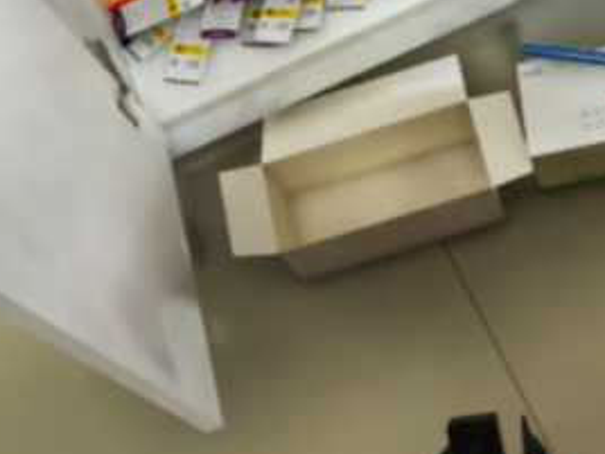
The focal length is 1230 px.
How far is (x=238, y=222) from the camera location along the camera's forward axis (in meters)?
1.28

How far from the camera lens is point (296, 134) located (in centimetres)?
133.5

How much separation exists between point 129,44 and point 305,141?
21.5 cm

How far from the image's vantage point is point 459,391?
1.25m

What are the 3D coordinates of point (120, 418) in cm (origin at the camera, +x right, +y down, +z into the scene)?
(-18.8, 20.0, 135.3)

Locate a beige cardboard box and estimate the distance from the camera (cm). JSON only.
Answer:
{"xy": [328, 170], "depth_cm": 135.2}

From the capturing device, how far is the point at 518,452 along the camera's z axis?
121.0 centimetres

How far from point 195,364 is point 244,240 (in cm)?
16.4

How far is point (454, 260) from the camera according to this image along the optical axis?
1.30 meters

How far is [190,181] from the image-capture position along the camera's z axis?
143.5cm

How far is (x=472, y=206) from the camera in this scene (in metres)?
1.25

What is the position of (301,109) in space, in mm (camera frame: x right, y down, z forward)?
(-1, -131, 1375)

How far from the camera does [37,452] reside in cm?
136.9
